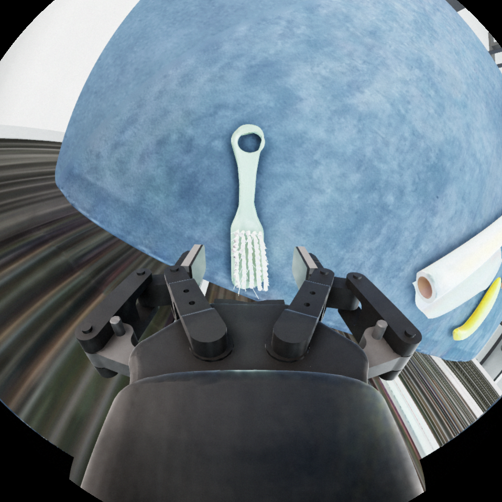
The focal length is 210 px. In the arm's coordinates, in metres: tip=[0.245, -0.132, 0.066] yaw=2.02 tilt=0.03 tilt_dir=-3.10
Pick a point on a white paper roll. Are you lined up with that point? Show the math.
White paper roll: at (468, 271)
Where the gripper would land: (248, 240)
Gap right in the image ≈ 0.307 m
Gap up in the image ≈ -0.036 m
Image right, in the arm's axes = (cos(yaw), sin(yaw)) = (cos(2.02), sin(2.02)) = (-0.434, 0.901)
Image up, in the arm's axes = (-sin(yaw), cos(yaw)) = (-0.901, -0.434)
Move = gap right × image right + gap up × image up = 0.307 × (-0.434, 0.901) + (-0.036) × (-0.901, -0.434) = (-0.101, 0.292) m
New position = tip + move = (0.245, -0.132) + (-0.101, 0.292) = (0.144, 0.160) m
Distance to move = √((-0.101)² + 0.292²) = 0.309 m
Lined up (within 0.02 m)? 0.309 ≥ 0.02, so no
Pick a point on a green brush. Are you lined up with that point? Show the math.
Green brush: at (250, 264)
Where the gripper would land: (248, 240)
Gap right in the image ≈ 0.001 m
Gap up in the image ≈ -0.021 m
Image right, in the arm's axes = (cos(yaw), sin(yaw)) = (cos(2.02), sin(2.02)) = (-0.434, 0.901)
Image up, in the arm's axes = (-sin(yaw), cos(yaw)) = (-0.901, -0.434)
Move = gap right × image right + gap up × image up = 0.001 × (-0.434, 0.901) + (-0.021) × (-0.901, -0.434) = (0.018, 0.010) m
New position = tip + move = (0.245, -0.132) + (0.018, 0.010) = (0.263, -0.122) m
Distance to move = √(0.018² + 0.010²) = 0.021 m
Lined up (within 0.02 m)? 0.021 ≥ 0.02, so no
